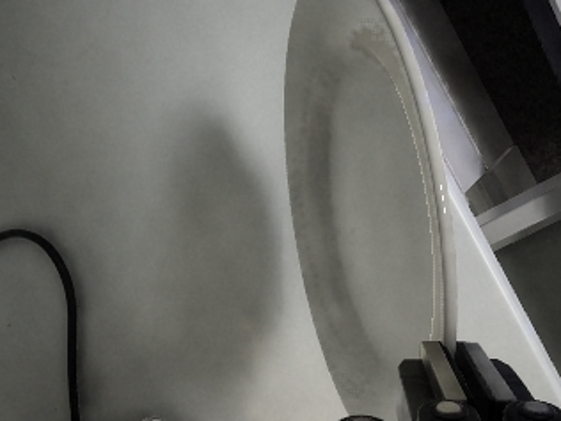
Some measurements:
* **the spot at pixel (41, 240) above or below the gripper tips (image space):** Above.
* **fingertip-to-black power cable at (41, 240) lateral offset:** Left 24.1 cm.
